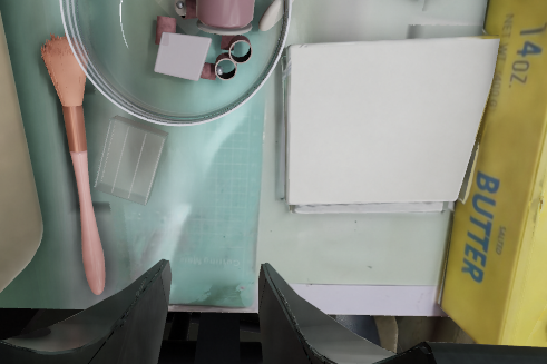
Does the direction the gripper faces take it within 0.05 meters of the spot at (429, 74)?

nope

Is the gripper more to the left than the pink soft brush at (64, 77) is?

nope

Does the TCP fall short of the pink soft brush after 0.088 meters along its heading?

yep

How much reach is still needed along the approach axis to get level with the small clear plastic case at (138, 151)?

0.121 meters

For alignment with the small clear plastic case, what lateral step should the arm take?

left by 0.058 meters

The gripper tips — how far from the spot at (486, 66)?

0.211 meters

